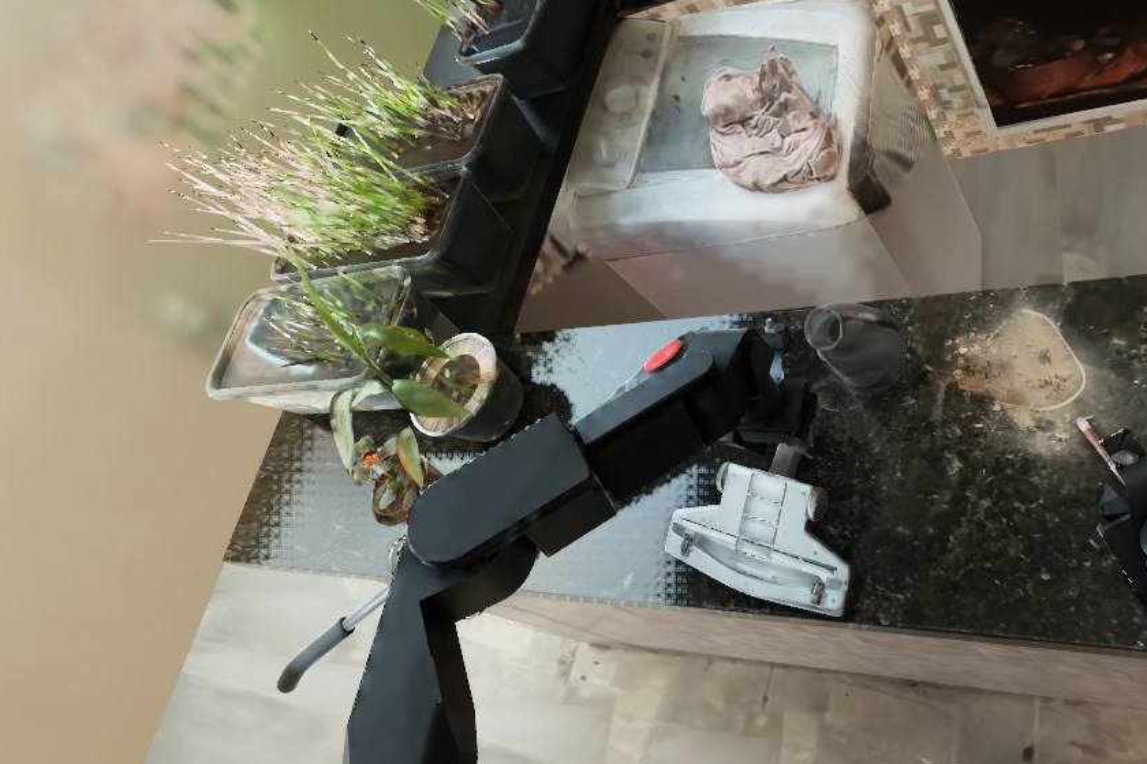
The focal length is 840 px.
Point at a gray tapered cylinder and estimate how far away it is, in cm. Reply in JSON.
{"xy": [870, 347], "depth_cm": 89.0}
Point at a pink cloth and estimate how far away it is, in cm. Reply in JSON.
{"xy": [763, 142], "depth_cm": 143.4}
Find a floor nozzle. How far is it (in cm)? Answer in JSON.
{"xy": [783, 545], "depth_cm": 91.3}
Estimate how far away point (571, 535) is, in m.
0.785
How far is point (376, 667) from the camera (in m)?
0.689
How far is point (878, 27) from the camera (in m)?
1.525
